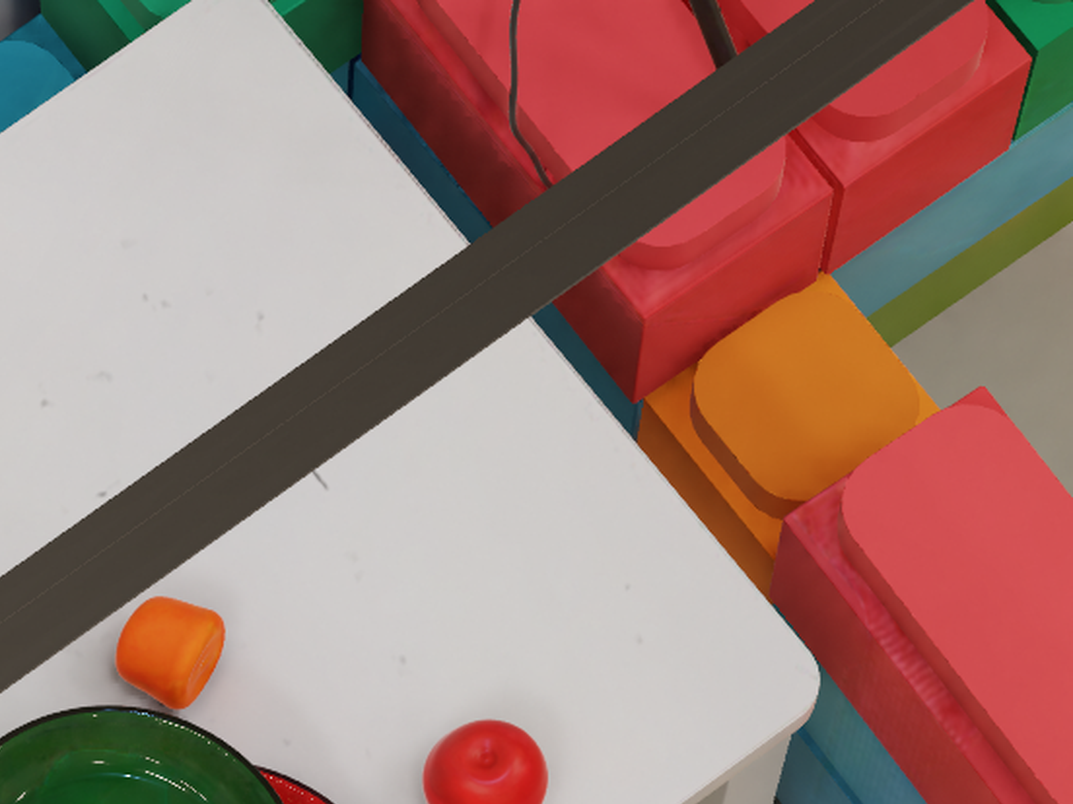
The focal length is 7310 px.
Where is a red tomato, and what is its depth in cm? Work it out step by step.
Pixel: (500, 760)
Edge pixels: (422, 781), (547, 781)
Span in pixels = 547 - 422 = 125 px
Physical span: about 7.5 cm
Depth = focal length * physical span / span in pixels = 7310 * 7.5 / 125 = 438.6 cm
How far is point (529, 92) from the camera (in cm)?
459.8
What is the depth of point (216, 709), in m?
4.41
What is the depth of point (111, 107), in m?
4.54
